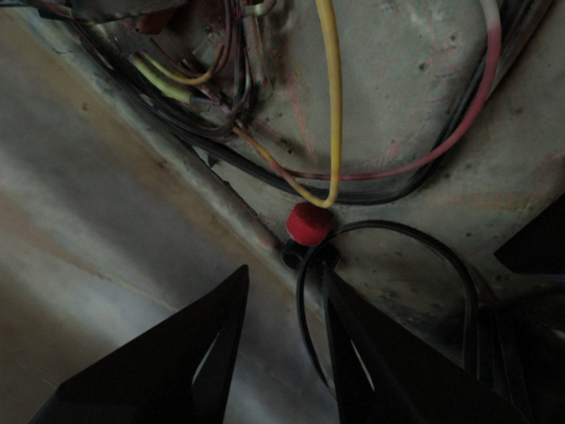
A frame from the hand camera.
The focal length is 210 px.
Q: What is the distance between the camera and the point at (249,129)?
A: about 13 centimetres
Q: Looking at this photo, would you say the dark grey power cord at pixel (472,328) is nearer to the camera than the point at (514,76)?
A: no
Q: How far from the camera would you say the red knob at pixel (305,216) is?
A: about 12 centimetres
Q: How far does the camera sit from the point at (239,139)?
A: about 14 centimetres
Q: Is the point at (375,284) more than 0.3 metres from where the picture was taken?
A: no
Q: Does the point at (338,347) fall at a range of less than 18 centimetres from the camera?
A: yes
